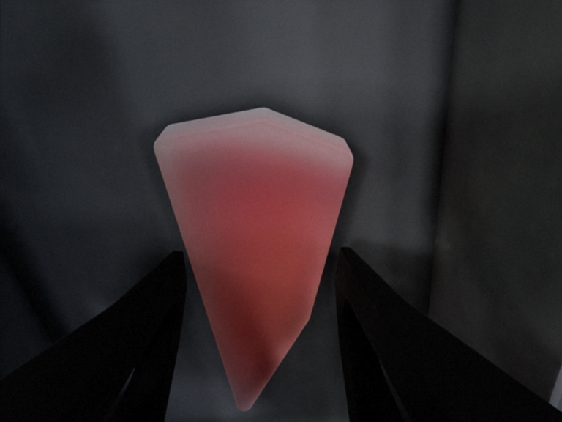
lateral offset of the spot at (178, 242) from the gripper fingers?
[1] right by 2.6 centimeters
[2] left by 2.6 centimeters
[2]
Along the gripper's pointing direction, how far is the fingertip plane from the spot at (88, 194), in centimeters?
1.2 centimeters
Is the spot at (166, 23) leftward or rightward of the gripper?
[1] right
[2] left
[2]
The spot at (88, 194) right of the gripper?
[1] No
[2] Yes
[1]
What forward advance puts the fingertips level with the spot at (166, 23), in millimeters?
18 millimeters
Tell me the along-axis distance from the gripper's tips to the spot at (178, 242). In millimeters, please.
10 millimeters
